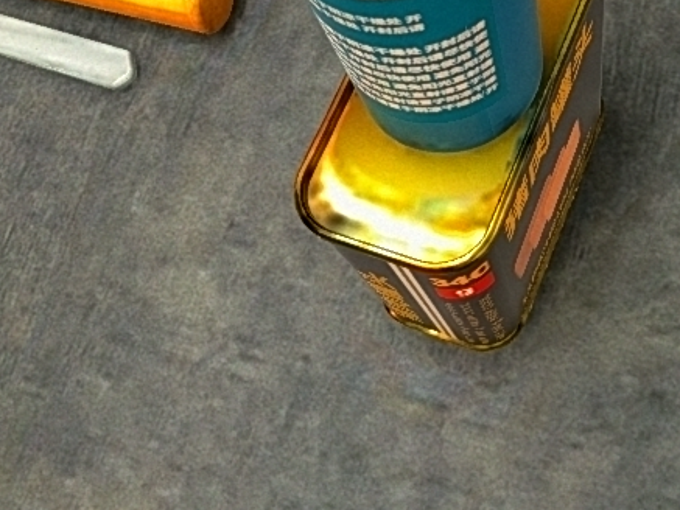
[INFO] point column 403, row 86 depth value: 14.5 centimetres
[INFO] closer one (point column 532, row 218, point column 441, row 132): Point column 441, row 132
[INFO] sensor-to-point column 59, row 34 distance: 31.8 centimetres
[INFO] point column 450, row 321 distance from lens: 21.7 centimetres
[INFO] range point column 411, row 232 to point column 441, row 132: 2.3 centimetres
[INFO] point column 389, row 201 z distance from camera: 17.5 centimetres
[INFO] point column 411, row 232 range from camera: 17.1 centimetres
